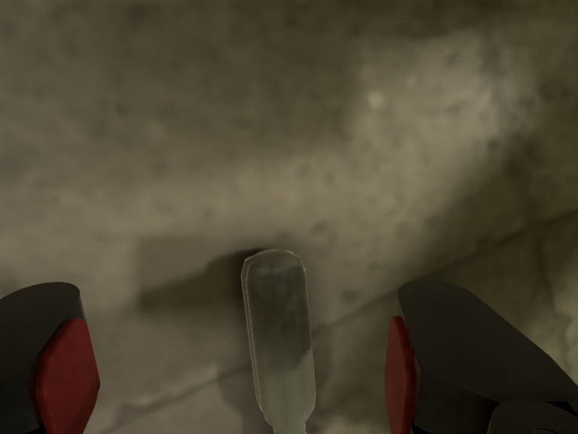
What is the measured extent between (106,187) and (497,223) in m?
0.20

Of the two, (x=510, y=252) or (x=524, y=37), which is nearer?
(x=524, y=37)

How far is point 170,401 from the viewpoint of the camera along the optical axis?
0.663ft

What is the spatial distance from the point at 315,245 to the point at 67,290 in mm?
110

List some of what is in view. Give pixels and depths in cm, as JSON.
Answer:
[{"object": "grey handled screwdriver", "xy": [263, 297], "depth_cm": 17.1}]

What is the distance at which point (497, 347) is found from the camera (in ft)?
0.35

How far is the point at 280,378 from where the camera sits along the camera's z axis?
0.588 feet

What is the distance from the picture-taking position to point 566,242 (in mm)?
228

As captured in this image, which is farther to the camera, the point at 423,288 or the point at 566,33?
the point at 566,33

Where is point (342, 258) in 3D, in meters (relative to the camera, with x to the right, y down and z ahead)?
(0.027, 0.021, 0.204)

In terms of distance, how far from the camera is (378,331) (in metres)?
0.22

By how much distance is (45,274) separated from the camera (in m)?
0.18

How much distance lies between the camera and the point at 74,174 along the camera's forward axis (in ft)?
0.56

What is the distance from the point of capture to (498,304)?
22.8cm

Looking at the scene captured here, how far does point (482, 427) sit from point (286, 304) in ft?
0.30

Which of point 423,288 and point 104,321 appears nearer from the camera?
point 423,288

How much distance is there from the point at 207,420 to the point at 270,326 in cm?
7.6

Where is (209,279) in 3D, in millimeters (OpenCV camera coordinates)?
(-38, 30, 193)
